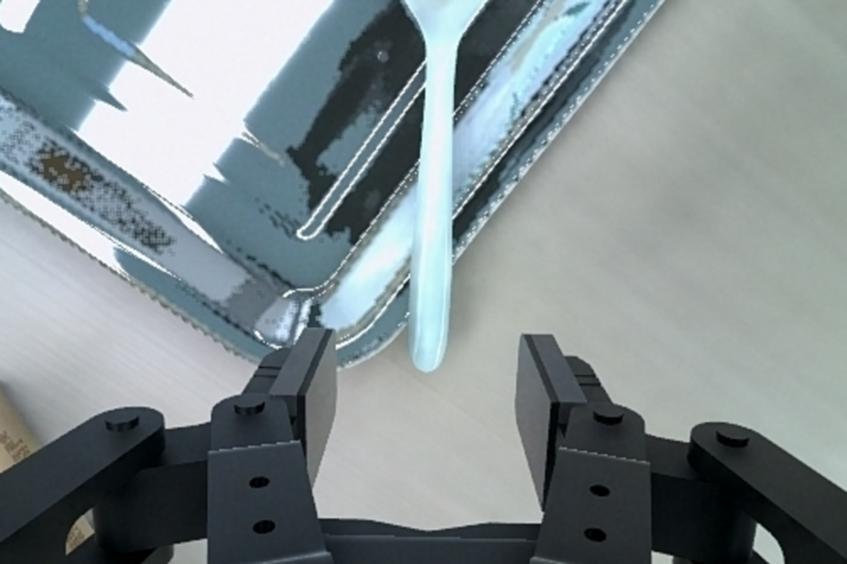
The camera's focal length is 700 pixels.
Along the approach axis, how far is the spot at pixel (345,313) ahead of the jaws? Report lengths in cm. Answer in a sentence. Depth-wise, along the approach, the spot at pixel (345,313) lies in front of the fingers by 6.4 cm.
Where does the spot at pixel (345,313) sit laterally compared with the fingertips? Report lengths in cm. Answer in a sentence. The TCP must translate sideways to align with the spot at pixel (345,313), by 2.6 cm left.
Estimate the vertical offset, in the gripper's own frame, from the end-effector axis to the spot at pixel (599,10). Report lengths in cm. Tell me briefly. It's 8.2 cm up.
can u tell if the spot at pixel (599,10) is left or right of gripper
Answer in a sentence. The side of the gripper that the spot at pixel (599,10) is on is the right.
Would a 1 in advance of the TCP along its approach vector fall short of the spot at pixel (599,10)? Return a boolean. true
